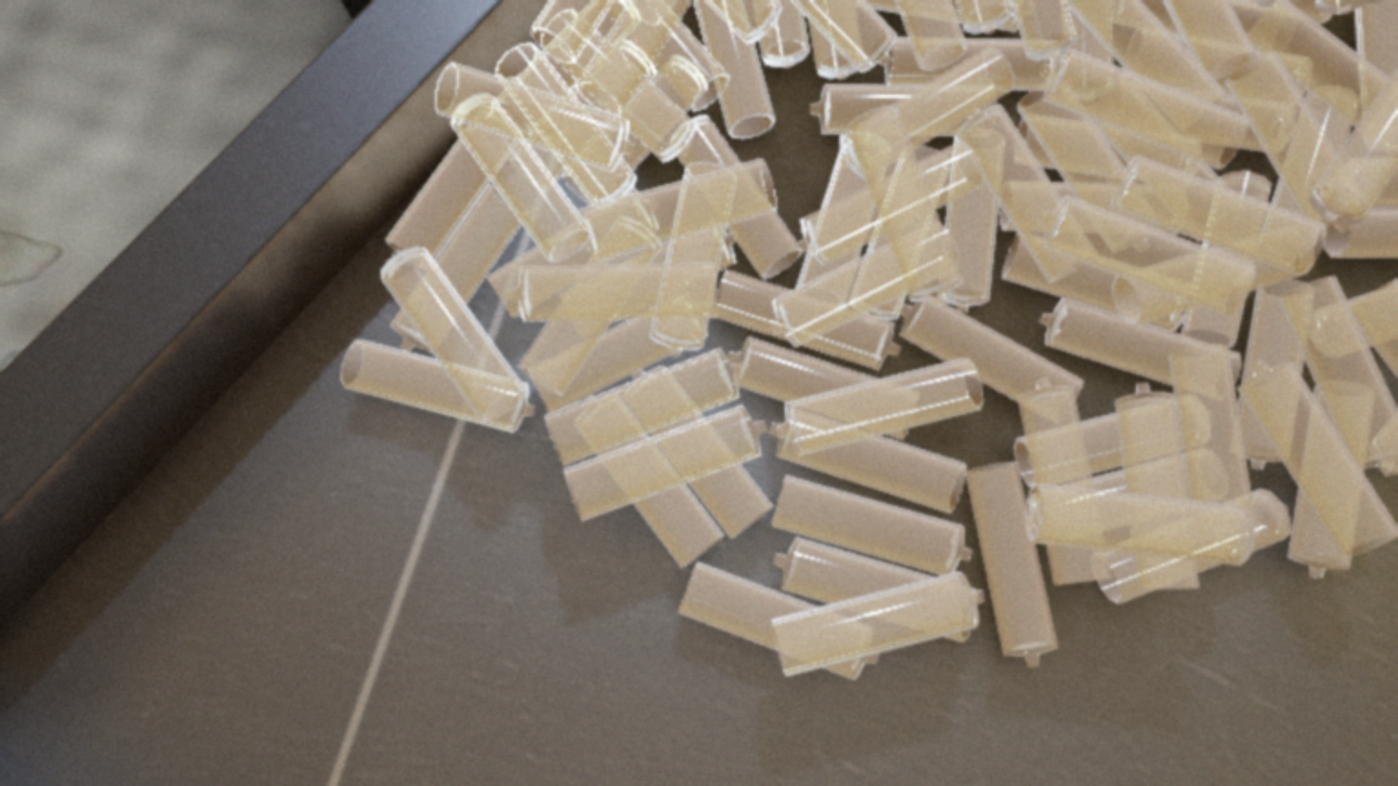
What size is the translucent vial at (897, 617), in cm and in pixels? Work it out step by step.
Actual span ~ 5.4 cm
Edge pixels: (777, 648), (984, 595)
Span in pixels = sqrt((984 - 777)**2 + (648 - 595)**2) = 214 px
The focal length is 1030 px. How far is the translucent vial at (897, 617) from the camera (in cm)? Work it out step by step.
Distance = focal length * actual span / span in pixels = 1030 * 5.4 / 214 = 26.0 cm
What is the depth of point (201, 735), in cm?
27.2
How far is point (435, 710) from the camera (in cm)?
27.3
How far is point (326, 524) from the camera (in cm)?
28.5
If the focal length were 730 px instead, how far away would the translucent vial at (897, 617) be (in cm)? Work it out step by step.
Distance = focal length * actual span / span in pixels = 730 * 5.4 / 214 = 18.4 cm
